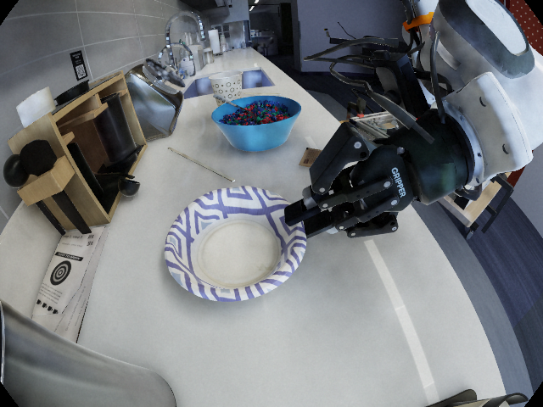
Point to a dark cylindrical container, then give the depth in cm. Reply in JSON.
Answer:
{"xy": [110, 123], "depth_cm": 31.8}

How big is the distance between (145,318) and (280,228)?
0.604 ft

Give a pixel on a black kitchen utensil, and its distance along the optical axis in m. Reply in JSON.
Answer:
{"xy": [32, 158], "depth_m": 0.159}

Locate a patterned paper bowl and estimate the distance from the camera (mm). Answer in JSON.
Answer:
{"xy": [232, 231], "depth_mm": 270}

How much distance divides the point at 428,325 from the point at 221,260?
236 mm

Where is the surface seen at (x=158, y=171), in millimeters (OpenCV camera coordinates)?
(-216, -61, 387)

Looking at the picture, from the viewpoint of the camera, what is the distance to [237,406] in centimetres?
13.1

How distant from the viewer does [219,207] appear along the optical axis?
27.8 centimetres

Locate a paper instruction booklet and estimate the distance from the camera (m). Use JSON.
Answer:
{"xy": [69, 250], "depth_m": 0.250}

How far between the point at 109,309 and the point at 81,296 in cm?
5.8

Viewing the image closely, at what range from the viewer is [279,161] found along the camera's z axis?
0.381m

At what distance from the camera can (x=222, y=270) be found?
0.760ft

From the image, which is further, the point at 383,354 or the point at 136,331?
the point at 136,331

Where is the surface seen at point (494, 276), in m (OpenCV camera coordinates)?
(1.519, 0.500, 0.920)

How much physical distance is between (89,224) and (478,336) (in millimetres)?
562

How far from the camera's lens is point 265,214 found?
0.271m

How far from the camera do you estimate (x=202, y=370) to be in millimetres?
155

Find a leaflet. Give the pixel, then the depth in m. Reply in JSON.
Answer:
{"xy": [66, 328], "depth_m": 0.162}

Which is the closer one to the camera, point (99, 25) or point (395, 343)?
point (395, 343)

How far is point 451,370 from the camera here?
4.82 inches

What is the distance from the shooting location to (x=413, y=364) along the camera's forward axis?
0.140 metres

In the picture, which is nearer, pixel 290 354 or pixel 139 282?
pixel 290 354
